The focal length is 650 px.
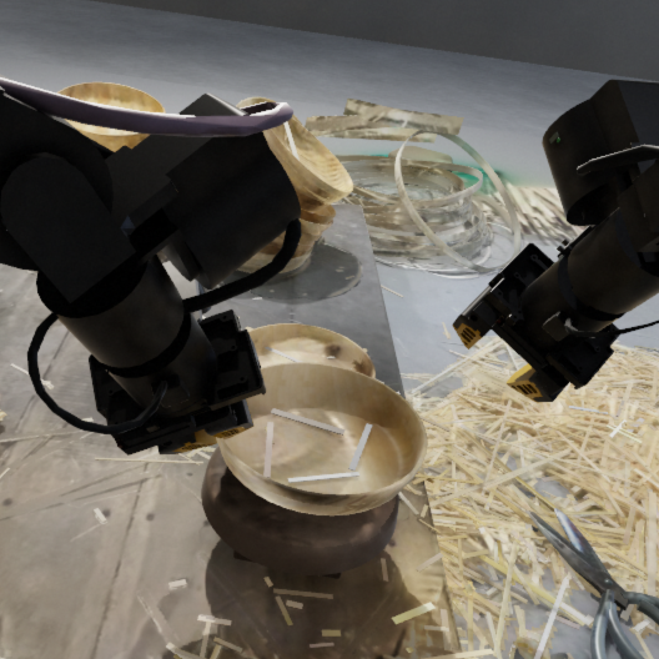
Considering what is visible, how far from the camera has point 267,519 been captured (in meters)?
0.448

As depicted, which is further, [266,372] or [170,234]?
[266,372]

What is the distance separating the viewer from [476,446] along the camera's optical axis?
81.1cm

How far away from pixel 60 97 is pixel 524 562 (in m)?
0.606

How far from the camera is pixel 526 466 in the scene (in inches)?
30.78

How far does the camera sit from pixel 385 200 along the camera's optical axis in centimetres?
132.0

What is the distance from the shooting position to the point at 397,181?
126.9cm

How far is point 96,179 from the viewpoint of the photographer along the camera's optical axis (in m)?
0.256

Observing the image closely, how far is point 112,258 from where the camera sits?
26.8 centimetres

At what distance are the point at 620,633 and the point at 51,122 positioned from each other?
61.6 centimetres

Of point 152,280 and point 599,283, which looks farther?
point 599,283

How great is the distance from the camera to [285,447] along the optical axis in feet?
1.601

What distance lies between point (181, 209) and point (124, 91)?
855 mm

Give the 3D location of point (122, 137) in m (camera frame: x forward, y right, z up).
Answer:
(0.942, -0.293, 0.263)

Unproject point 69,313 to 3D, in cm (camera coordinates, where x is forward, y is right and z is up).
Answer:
(28.9, -11.8, 0.7)

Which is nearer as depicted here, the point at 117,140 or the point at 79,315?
the point at 79,315

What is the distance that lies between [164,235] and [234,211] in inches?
1.38
